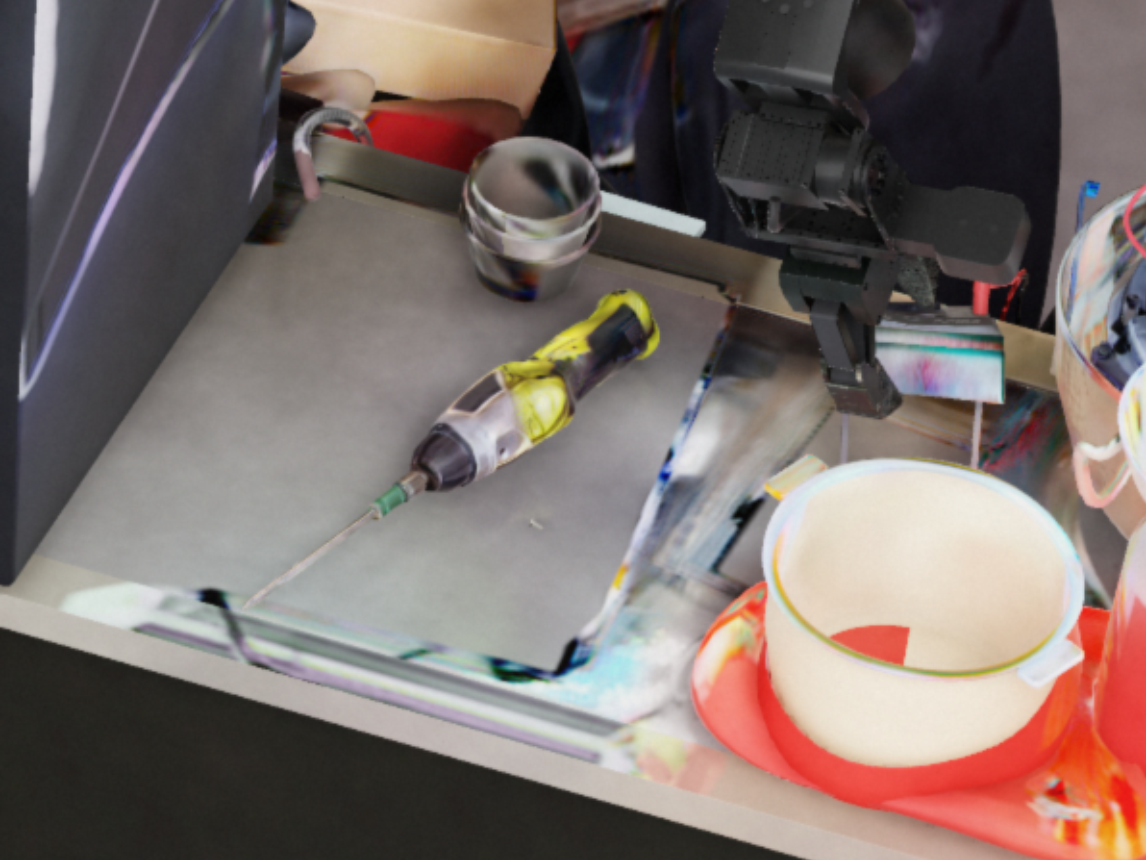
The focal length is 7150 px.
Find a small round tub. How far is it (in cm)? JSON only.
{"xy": [548, 170], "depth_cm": 460.9}
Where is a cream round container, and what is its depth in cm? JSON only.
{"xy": [935, 578], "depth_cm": 439.7}
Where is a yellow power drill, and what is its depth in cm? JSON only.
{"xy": [548, 387], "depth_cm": 445.7}
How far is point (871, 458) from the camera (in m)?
4.34
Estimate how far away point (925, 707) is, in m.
4.23
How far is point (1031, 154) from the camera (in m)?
5.49
